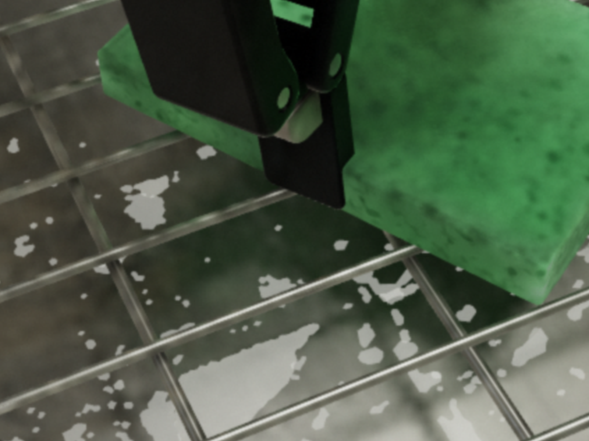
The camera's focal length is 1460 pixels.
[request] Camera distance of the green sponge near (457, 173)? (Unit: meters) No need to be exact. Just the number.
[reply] 0.32
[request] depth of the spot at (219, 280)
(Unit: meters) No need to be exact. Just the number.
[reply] 0.36
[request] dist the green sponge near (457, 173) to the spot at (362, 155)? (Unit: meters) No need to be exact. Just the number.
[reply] 0.02
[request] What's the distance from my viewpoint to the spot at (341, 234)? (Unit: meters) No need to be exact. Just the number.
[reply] 0.36
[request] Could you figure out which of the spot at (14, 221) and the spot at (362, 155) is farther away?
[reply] spot at (14, 221)
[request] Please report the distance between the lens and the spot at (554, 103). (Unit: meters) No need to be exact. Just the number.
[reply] 0.33
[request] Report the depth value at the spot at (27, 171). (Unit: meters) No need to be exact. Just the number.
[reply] 0.38
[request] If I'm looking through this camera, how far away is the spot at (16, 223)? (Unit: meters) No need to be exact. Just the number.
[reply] 0.37
